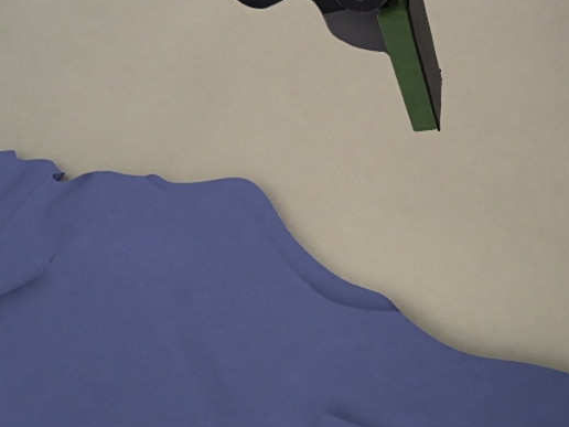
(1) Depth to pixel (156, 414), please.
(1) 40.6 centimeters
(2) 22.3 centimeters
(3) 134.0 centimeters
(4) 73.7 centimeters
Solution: (2)
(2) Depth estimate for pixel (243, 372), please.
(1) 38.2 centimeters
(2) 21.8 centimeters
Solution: (2)
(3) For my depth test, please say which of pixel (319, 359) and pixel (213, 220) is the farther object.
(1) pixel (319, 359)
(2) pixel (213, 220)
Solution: (2)
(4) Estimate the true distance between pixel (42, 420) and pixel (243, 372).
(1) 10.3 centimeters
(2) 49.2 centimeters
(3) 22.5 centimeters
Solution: (1)
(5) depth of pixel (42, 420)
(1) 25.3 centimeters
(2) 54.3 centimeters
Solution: (1)
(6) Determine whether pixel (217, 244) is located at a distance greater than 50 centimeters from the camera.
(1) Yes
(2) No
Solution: (2)
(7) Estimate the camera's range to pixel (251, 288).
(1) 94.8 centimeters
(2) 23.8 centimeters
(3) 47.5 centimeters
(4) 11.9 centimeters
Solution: (2)
